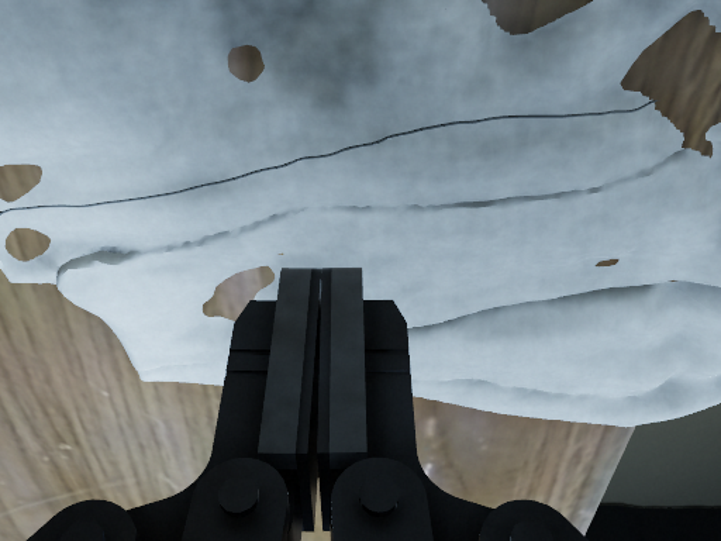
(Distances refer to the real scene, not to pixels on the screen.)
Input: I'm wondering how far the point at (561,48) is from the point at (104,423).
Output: roughly 17.0 centimetres
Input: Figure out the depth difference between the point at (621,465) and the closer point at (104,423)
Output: roughly 165.8 centimetres
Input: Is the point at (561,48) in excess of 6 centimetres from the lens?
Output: yes
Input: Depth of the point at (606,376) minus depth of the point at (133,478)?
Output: roughly -5.1 centimetres
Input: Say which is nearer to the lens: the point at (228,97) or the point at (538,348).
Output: the point at (228,97)
